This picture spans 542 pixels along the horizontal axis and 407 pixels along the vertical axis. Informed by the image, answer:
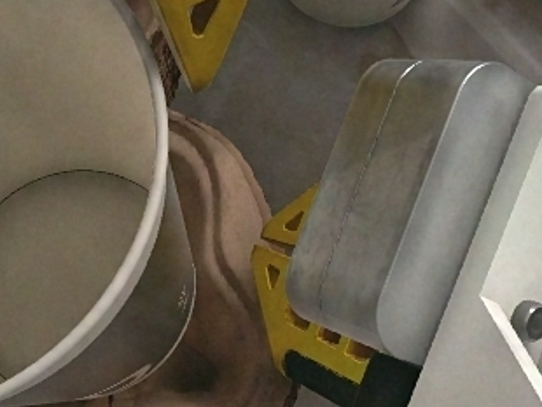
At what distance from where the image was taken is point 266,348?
248mm

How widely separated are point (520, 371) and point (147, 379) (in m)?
0.185

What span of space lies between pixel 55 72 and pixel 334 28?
18.7cm

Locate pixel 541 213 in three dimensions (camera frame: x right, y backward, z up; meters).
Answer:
(0.036, -0.127, -0.001)

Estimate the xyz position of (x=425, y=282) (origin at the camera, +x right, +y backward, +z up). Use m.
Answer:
(0.020, -0.125, -0.010)

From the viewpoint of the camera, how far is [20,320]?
25.0cm

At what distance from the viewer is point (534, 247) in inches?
4.99

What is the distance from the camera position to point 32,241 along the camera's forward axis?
0.255 meters

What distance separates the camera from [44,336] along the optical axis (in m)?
0.248

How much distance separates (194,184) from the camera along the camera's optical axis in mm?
264

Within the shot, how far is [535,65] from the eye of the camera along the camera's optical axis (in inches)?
14.79

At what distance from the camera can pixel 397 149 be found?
129mm

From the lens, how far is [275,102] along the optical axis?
369 mm

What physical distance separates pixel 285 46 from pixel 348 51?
0.025 meters

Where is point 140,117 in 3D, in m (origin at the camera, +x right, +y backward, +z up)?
(-0.027, -0.203, 0.018)

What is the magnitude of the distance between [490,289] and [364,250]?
1.7cm

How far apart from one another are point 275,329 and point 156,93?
0.085m
